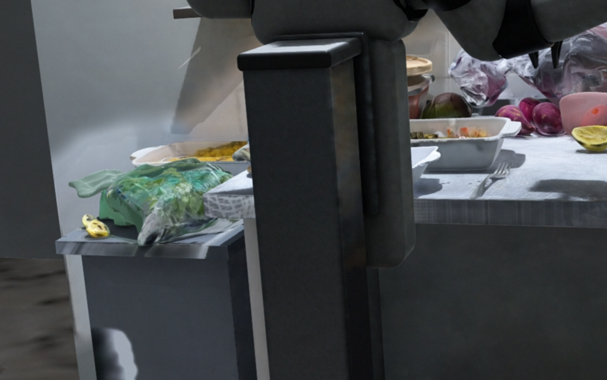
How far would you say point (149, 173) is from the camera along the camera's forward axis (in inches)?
79.79

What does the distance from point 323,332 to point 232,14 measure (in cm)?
41.7

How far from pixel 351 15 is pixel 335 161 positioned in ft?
0.663

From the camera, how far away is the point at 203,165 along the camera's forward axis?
202.3 cm

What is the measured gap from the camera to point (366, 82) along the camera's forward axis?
130.5 centimetres

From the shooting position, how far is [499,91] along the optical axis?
83.17 inches

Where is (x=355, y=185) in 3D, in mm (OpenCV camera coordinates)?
(61, -5, 1290)

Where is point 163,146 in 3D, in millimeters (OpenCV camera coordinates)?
(-312, -97, 2452)

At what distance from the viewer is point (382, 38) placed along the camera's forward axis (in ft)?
4.326

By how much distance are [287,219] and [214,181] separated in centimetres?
74.7

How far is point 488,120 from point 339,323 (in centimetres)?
78.1

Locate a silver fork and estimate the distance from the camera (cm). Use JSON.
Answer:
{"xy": [475, 193], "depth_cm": 163.6}

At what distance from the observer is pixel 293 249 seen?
1257 mm

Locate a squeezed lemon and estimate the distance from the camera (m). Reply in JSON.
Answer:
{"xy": [589, 142], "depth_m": 1.867}

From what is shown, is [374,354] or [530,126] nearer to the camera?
[530,126]

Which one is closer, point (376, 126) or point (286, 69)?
point (286, 69)

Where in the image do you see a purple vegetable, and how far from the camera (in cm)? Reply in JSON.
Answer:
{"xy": [549, 123], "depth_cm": 201.8}

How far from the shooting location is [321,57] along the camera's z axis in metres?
1.186

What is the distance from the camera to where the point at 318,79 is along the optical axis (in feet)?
3.929

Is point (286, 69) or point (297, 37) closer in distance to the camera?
point (286, 69)
